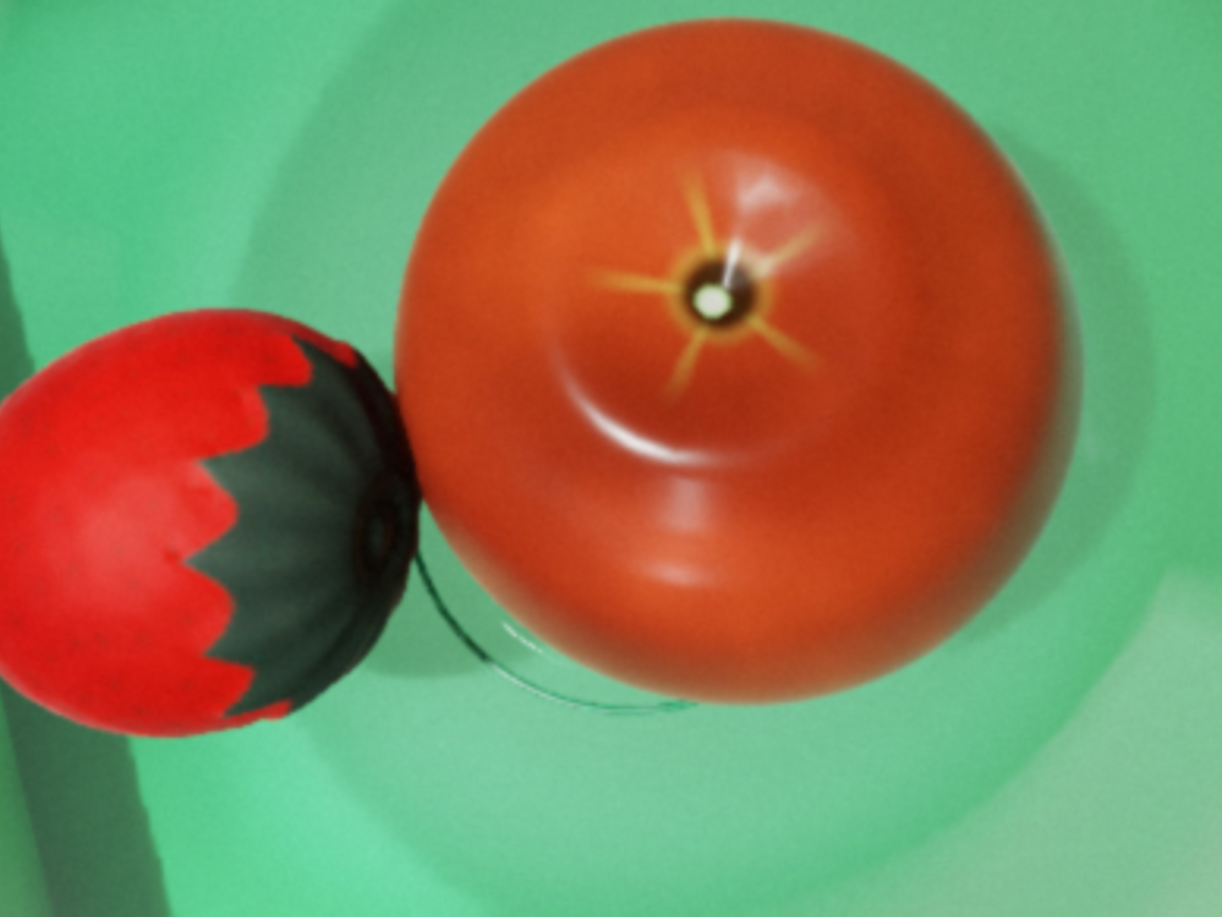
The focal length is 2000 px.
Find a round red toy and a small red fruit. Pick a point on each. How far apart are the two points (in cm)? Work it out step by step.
Round red toy: at (666, 285), depth ≈ 18.9 cm
Small red fruit: at (124, 524), depth ≈ 18.2 cm
Difference across the image ≈ 5.4 cm
Depth difference = 18.9 − 18.2 = 0.7 cm
Total distance = √(difference across the image² + depth difference²) = √(5.4² + 0.7²) = 5.4 cm
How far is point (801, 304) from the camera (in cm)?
18.7
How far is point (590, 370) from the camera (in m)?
0.186
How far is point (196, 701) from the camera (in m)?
0.189
